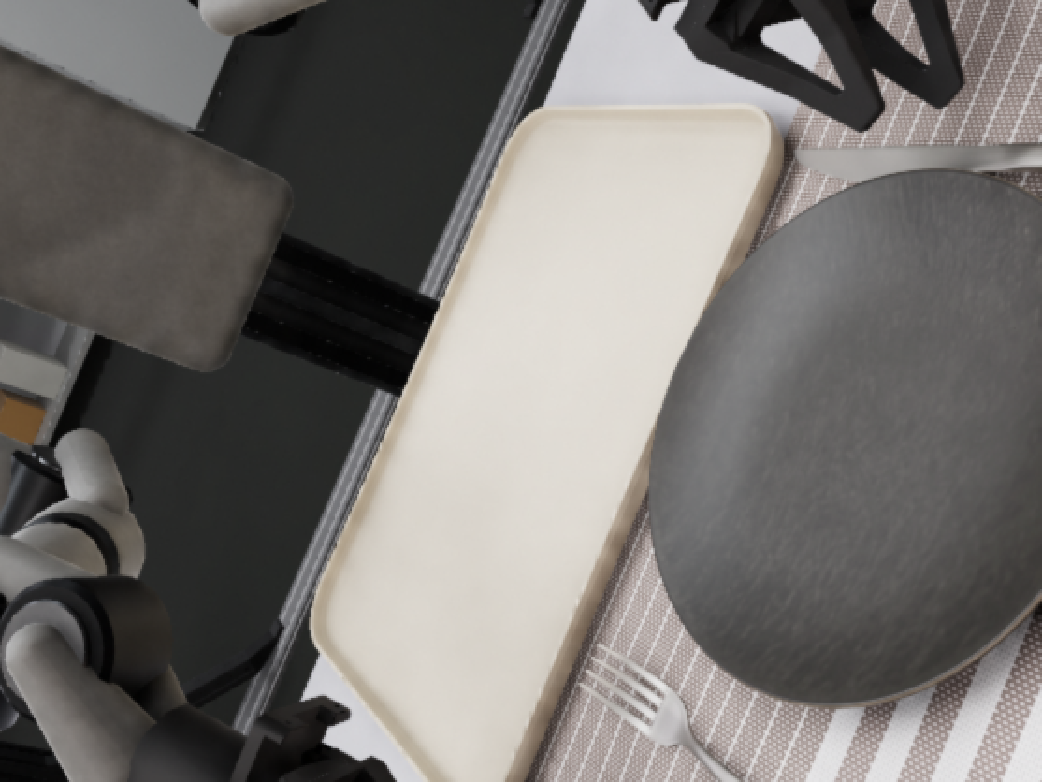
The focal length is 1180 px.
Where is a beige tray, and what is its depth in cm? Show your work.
Location: (571, 313)
Edge pixels: (394, 746), (665, 104)
Size in pixels = √((665 − 394)² + (746 − 104)²) = 697 px
Real size ≈ 38.9 cm
Depth = focal length × real size / size in pixels = 1180 × 38.9 / 697 = 65.9 cm
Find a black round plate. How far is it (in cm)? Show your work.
Location: (902, 393)
Edge pixels: (845, 189), (845, 709)
Size in pixels = 709 − 189 = 520 px
Real size ≈ 20.9 cm
Depth = focal length × real size / size in pixels = 1180 × 20.9 / 520 = 47.4 cm
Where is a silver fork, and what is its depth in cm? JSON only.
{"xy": [670, 706], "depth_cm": 49.6}
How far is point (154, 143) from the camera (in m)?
0.878
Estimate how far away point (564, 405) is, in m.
0.639
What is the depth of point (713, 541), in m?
0.491
